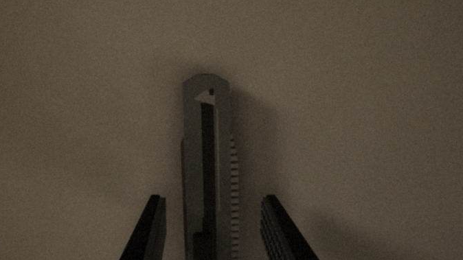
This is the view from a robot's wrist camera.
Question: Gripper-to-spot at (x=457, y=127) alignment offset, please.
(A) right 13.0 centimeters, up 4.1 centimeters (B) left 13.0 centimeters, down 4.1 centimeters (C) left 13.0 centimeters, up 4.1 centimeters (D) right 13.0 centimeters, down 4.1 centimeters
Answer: (A) right 13.0 centimeters, up 4.1 centimeters

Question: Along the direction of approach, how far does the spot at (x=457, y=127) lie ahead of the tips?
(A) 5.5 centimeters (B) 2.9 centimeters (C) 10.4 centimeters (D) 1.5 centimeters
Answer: (D) 1.5 centimeters

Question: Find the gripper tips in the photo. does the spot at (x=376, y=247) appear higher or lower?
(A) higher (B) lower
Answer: (B) lower

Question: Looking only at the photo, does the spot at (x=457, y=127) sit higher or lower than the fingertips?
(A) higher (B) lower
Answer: (A) higher

